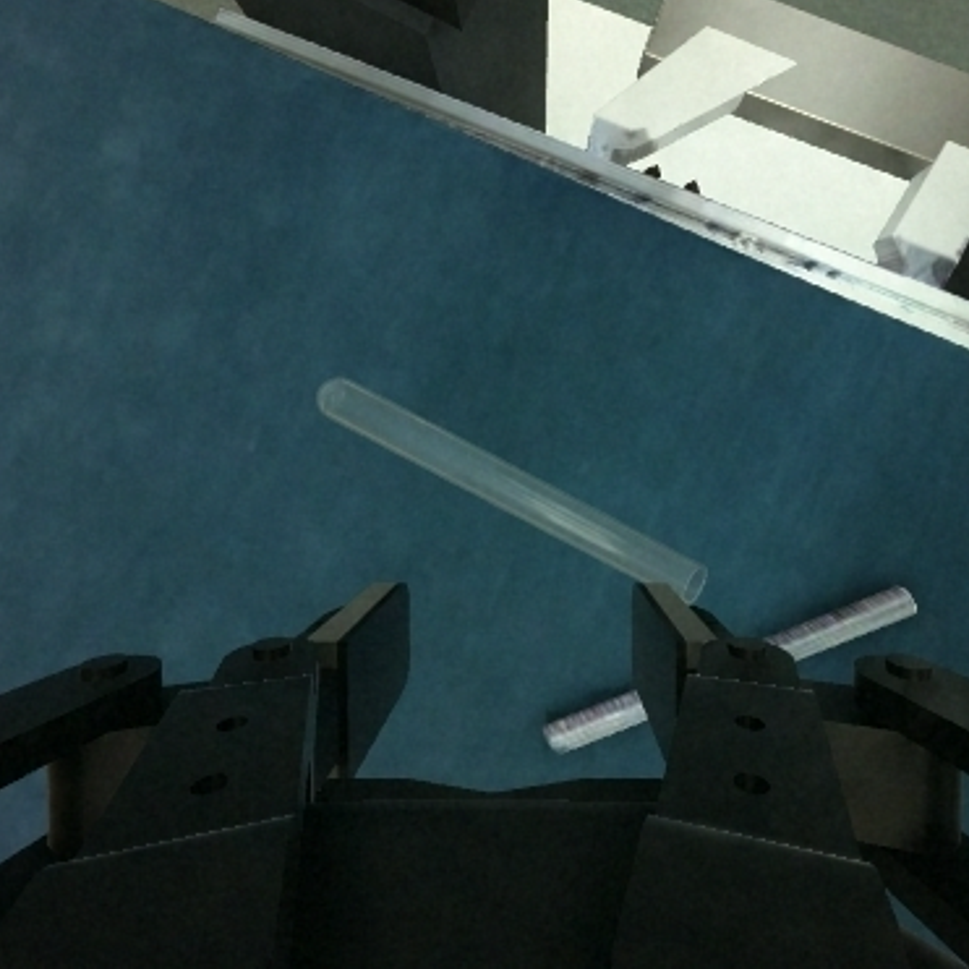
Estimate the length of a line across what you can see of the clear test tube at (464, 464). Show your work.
Physical span ≈ 19.7 cm
Opposite edges: (319, 388), (702, 589)
Apparent span = √((702 − 319)² + (589 − 388)²) = 433 px
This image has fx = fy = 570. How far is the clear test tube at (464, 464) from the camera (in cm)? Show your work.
Depth = focal length × physical span ÷ apparent span = 570 × 19.7 ÷ 433 = 25.9 cm
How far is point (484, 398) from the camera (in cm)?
27.9
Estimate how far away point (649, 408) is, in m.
0.279
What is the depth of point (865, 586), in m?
0.280
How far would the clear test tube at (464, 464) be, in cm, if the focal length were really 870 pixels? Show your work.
Depth = focal length × physical span ÷ apparent span = 870 × 19.7 ÷ 433 = 39.6 cm
